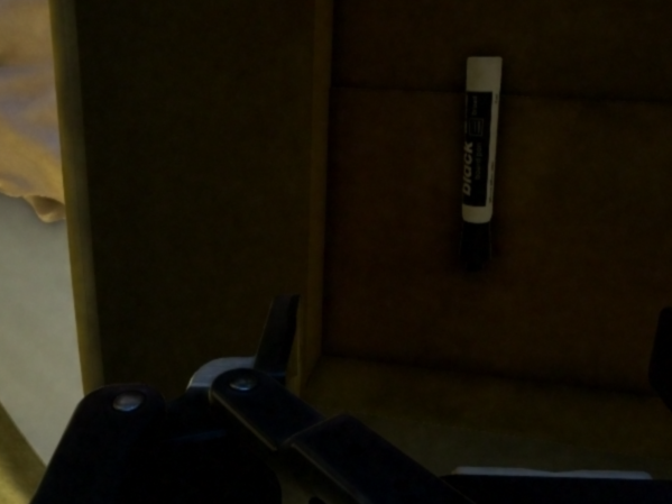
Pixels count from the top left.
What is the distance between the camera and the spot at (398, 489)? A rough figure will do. I'd say 9 cm.
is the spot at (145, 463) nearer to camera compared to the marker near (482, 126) yes
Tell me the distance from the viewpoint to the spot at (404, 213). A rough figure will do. Roughly 39 cm.
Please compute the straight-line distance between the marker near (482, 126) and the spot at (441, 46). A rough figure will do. The distance is about 5 cm.
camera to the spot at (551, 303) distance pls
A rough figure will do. Estimated at 39 cm.
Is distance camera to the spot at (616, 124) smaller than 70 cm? yes
